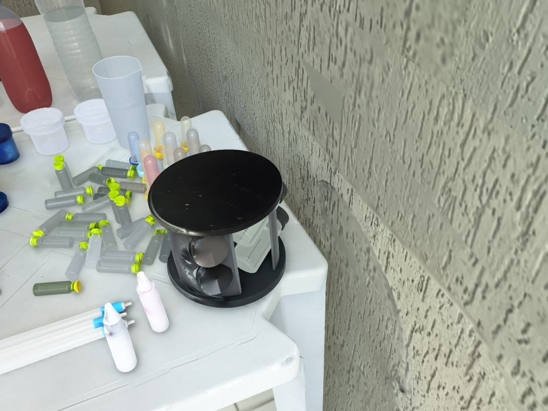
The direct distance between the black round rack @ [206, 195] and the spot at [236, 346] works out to 0.207 metres.
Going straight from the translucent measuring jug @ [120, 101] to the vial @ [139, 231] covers 0.283 metres.
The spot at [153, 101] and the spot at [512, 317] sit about 1.090 metres from each other.
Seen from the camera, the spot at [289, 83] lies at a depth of 0.733 metres.
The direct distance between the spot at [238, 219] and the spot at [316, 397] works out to 0.546 metres.
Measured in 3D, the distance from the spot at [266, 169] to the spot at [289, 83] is 0.176 metres.
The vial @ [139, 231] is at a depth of 0.740 metres.
